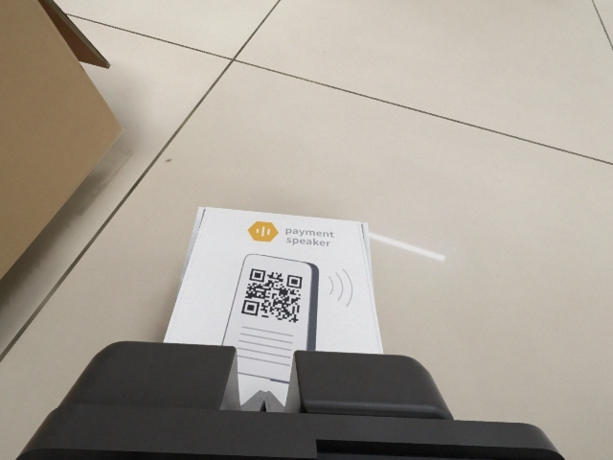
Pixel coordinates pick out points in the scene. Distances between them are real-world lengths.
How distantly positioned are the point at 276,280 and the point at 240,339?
0.142 ft

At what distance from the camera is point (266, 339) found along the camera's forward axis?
0.567ft

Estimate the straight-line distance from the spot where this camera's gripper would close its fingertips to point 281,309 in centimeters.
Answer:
5.1

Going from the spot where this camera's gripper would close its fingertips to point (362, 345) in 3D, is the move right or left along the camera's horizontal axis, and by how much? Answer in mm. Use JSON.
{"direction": "right", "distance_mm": 50}

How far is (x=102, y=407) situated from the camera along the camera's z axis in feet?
0.12

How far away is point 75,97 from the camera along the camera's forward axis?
268mm

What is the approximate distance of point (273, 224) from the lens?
0.23 meters

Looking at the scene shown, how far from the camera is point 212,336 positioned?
0.555 ft

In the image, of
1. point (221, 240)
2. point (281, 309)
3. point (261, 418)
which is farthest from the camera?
point (221, 240)

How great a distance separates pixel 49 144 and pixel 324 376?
310 mm

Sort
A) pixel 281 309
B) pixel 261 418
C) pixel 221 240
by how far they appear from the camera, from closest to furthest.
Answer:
pixel 261 418, pixel 281 309, pixel 221 240

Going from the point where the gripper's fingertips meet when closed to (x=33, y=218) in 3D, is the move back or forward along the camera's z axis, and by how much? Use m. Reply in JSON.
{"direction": "forward", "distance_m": 0.098}

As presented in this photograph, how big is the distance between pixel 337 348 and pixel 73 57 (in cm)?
31.2

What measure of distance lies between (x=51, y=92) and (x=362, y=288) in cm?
28.6

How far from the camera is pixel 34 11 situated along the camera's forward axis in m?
0.23

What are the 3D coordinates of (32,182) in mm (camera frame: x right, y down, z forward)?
(-216, -37, 242)

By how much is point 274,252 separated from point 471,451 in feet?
0.60

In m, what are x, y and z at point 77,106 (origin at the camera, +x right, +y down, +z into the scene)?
(-0.200, -0.107, 0.270)

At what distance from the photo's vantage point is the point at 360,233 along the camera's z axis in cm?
24.1

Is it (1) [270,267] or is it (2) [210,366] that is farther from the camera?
(1) [270,267]

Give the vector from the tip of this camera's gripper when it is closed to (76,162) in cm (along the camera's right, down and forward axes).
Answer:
(-18.4, -13.6, 12.7)

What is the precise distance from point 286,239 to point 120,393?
18.9 cm

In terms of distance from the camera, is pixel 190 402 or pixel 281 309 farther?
pixel 281 309

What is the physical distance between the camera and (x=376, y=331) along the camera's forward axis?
0.612 feet

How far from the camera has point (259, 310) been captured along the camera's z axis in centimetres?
18.4

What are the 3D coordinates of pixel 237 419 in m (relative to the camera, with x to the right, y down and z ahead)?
(-0.008, 0.021, 0.036)

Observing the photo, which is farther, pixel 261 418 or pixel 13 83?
pixel 13 83
